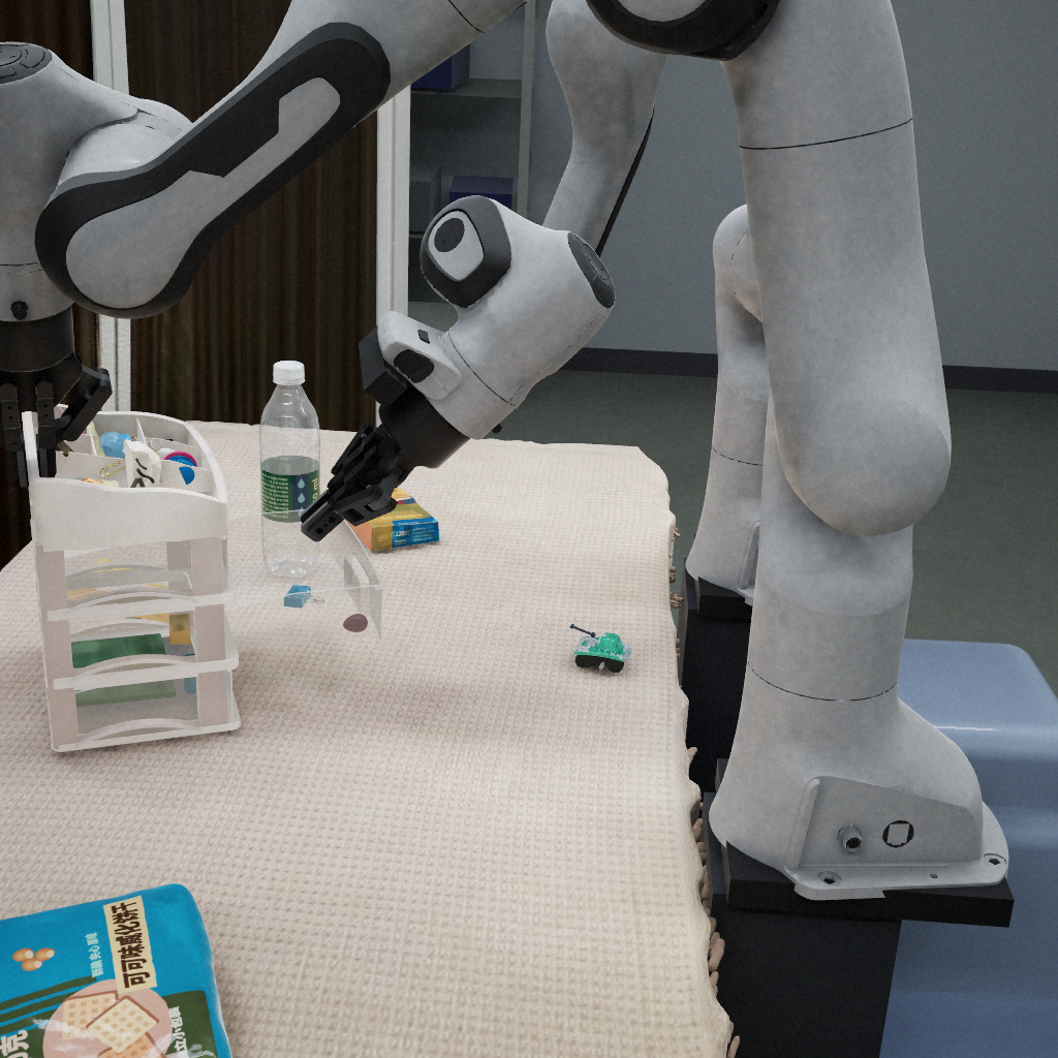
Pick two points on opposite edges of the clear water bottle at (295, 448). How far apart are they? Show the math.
Real size ≈ 6.1 cm
Edge pixels: (260, 448), (320, 448)
Size in the image = 320 - 260 = 60 px
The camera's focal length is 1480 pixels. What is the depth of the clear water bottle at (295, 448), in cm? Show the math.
Distance from the camera = focal length · real size / size in the image = 1480 · 6.1 / 60 = 150.5 cm
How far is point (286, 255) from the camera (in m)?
2.220
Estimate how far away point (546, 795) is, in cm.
120.4
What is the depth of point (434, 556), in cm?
165.2
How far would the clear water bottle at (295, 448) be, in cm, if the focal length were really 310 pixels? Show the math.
Distance from the camera = focal length · real size / size in the image = 310 · 6.1 / 60 = 31.5 cm
